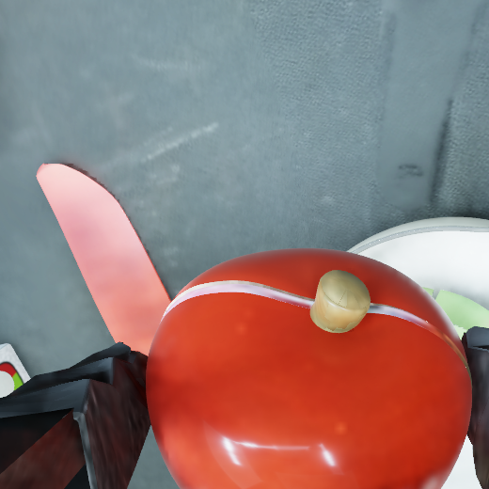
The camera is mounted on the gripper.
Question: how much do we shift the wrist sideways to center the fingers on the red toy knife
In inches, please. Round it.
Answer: 3 left

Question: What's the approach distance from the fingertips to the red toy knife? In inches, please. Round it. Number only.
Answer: 6

